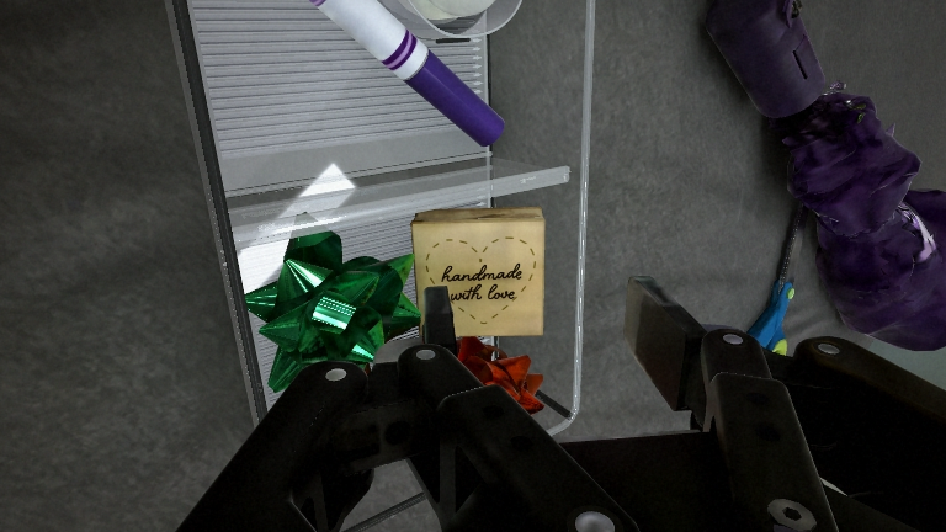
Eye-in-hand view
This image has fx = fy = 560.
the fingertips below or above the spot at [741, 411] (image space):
Above
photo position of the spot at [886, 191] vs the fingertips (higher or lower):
Higher
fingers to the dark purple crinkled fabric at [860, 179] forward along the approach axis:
16.9 cm
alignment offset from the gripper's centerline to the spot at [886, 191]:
Right by 26.0 cm, down by 1.2 cm
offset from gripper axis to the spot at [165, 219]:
Left by 11.7 cm, up by 2.1 cm
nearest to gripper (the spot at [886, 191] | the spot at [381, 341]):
The spot at [381, 341]
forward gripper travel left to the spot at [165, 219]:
3.0 cm
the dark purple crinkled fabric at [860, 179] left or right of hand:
Right
